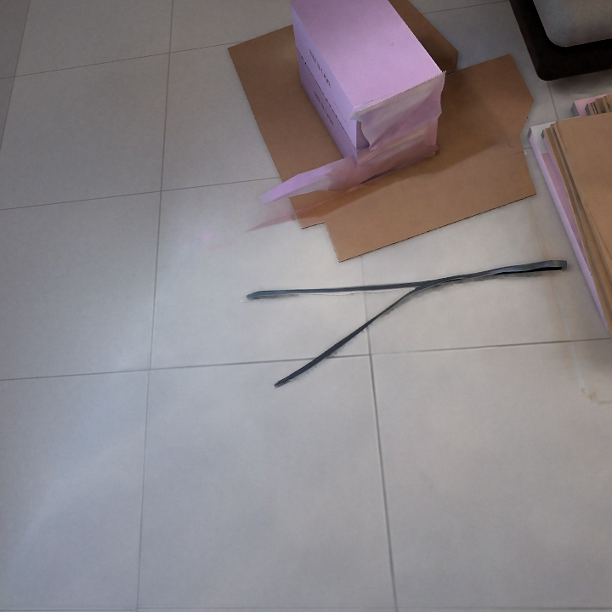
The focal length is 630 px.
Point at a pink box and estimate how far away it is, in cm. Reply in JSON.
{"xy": [382, 77], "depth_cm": 109.0}
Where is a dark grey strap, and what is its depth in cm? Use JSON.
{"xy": [297, 373], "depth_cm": 111.1}
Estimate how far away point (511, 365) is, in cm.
105.2
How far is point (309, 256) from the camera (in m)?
1.211
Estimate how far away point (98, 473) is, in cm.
110.6
